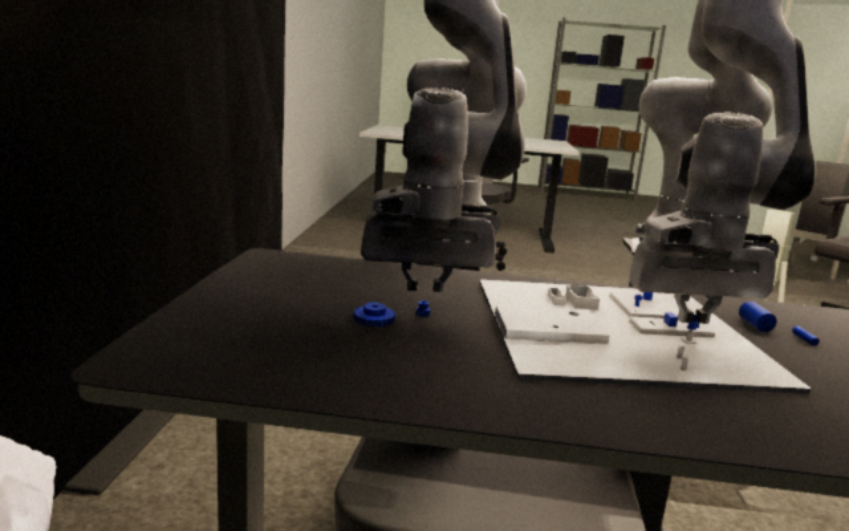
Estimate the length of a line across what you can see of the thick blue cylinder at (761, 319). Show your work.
True span ≈ 6.3 cm
Edge pixels: (740, 305), (774, 327)
Span in pixels = √((774 - 740)² + (327 - 305)²) = 40 px
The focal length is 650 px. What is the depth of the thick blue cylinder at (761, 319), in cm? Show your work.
Depth = focal length · true span / span in pixels = 650 · 6.3 / 40 = 102.4 cm
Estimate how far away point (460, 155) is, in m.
0.912
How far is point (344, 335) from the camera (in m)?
0.908
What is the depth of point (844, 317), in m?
1.154
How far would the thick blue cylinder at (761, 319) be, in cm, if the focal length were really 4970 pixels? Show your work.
Depth = focal length · true span / span in pixels = 4970 · 6.3 / 40 = 782.8 cm
